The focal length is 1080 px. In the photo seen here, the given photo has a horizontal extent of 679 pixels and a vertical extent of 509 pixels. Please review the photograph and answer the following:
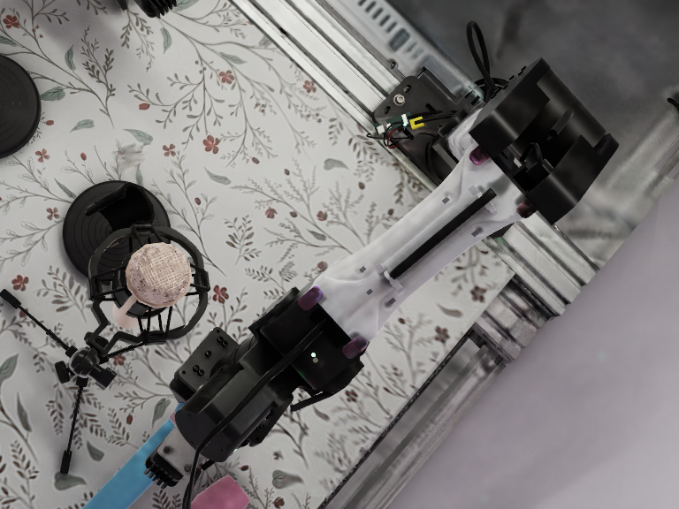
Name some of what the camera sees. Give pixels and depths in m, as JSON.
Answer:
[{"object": "black tripod stand", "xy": [92, 359], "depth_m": 0.811}]

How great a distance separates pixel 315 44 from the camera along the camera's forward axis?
3.956ft

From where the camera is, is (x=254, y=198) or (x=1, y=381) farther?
(x=254, y=198)

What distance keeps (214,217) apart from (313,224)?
0.11 metres

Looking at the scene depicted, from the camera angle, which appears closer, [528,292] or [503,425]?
[503,425]

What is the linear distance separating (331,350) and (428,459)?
1.354ft

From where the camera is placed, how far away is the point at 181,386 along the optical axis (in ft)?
3.31

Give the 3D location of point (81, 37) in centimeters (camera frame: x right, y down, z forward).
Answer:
(-27.6, -23.3, 114.8)

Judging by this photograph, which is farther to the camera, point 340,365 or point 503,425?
point 503,425

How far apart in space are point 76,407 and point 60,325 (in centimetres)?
9.9

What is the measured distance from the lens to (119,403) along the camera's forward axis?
1.12m

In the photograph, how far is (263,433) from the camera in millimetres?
999

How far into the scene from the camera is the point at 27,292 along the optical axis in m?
1.11

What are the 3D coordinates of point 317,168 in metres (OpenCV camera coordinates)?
(-0.024, -0.095, 1.191)

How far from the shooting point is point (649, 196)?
1.27 metres

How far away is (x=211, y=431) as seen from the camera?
0.83 m

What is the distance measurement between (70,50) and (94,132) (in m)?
0.09

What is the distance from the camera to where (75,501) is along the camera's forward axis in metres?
1.10
